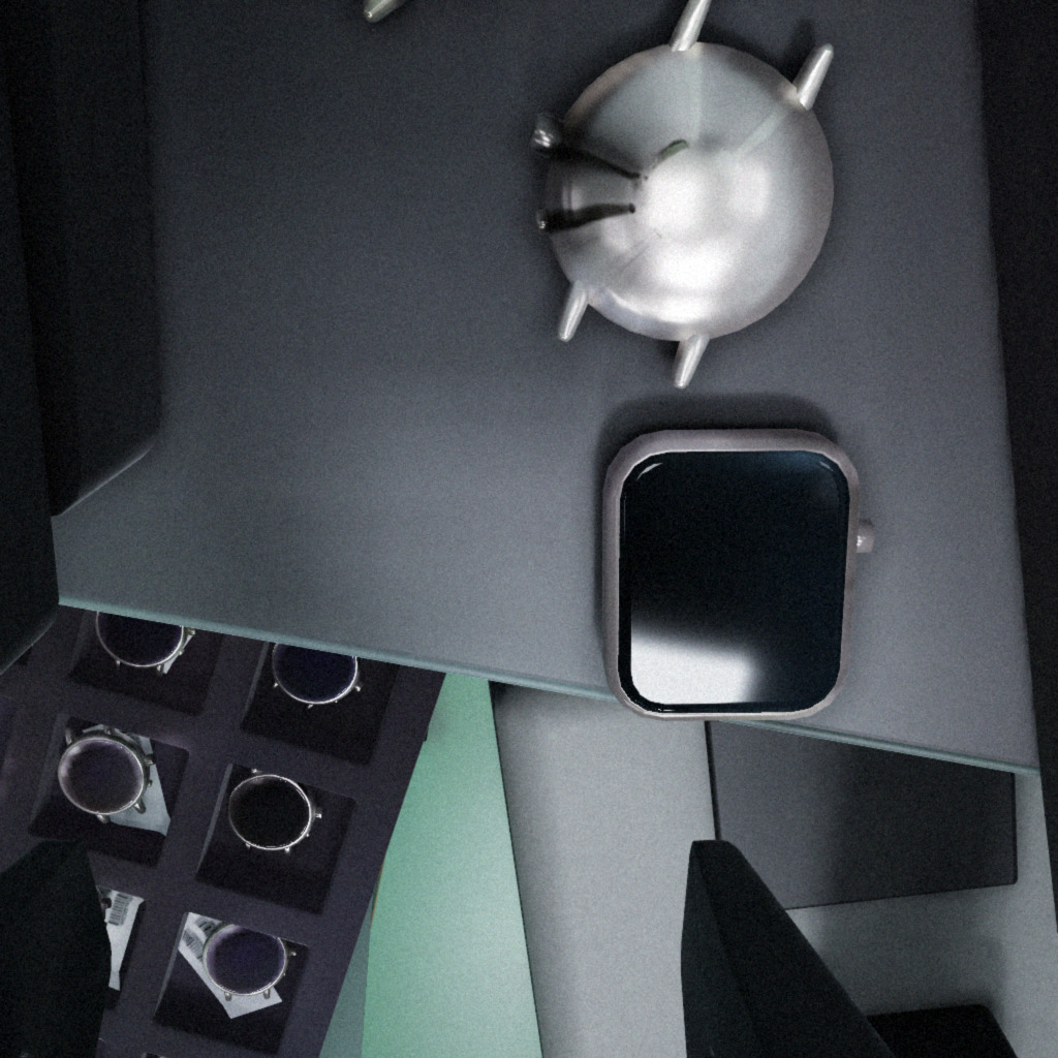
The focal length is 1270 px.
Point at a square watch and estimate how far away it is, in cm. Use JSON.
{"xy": [680, 607], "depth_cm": 18.6}
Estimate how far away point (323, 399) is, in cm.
18.9
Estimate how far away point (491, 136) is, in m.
0.180
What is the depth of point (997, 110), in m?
0.174
